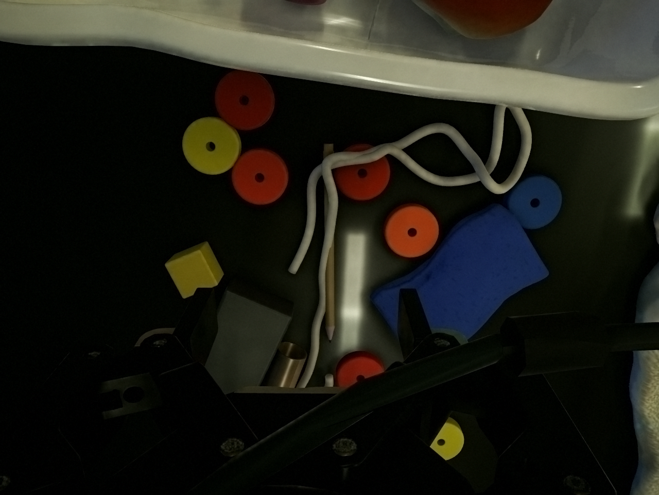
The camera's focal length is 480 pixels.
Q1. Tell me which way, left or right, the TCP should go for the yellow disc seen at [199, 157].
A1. Left.

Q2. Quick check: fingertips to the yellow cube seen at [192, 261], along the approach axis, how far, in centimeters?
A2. Approximately 10.9 centimeters.

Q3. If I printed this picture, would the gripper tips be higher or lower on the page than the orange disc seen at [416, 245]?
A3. Lower.

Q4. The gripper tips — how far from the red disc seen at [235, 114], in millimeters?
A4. Approximately 152 millimeters.

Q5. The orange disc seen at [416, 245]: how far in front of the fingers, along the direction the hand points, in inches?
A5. Approximately 4.8 inches.

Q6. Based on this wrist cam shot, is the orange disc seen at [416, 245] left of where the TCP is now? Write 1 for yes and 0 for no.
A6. 0

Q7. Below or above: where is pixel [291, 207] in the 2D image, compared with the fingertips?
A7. Above.

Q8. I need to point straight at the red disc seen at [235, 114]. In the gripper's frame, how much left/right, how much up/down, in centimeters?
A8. 5.0 centimeters to the left; 6.2 centimeters up.

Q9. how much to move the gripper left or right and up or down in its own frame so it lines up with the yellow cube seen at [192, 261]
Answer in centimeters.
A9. 8.3 centimeters to the left; 3.1 centimeters down.

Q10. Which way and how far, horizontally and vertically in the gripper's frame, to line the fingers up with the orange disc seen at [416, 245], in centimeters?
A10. 6.9 centimeters to the right; 2.5 centimeters down.

